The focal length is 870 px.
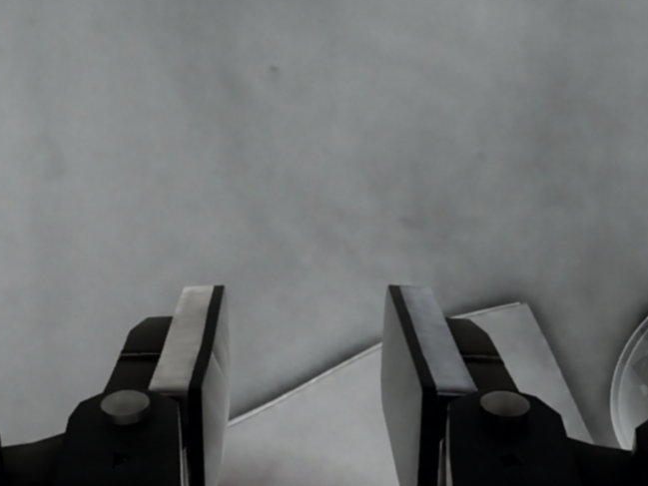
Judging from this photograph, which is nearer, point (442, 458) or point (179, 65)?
point (442, 458)

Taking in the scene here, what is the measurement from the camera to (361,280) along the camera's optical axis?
0.795 feet

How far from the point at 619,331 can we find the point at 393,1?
112 mm

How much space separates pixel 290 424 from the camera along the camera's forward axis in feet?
0.801

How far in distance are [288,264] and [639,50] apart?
108 millimetres

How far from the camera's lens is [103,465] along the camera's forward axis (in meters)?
0.081

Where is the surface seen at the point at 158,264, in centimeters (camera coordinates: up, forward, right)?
(-0.6, 24.0, -4.6)

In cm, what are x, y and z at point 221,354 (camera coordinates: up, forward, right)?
(-1.5, 11.8, -1.4)

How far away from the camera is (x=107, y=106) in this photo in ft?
0.745

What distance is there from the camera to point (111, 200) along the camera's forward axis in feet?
0.768

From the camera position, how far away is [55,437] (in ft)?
0.314

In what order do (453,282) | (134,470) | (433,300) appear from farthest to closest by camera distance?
1. (453,282)
2. (433,300)
3. (134,470)

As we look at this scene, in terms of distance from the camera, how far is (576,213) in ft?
0.783

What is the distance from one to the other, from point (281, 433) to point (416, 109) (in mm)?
98

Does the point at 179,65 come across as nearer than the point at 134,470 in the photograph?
No

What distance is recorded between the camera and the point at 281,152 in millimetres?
232

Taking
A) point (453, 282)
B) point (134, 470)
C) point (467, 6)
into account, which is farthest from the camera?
point (453, 282)

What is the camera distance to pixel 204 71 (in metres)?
0.225

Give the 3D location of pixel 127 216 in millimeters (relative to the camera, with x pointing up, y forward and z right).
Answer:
(7, 235, -54)

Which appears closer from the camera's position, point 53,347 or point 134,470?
point 134,470

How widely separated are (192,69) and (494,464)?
16.4cm

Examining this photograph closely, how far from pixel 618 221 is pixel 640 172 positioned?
0.014 m
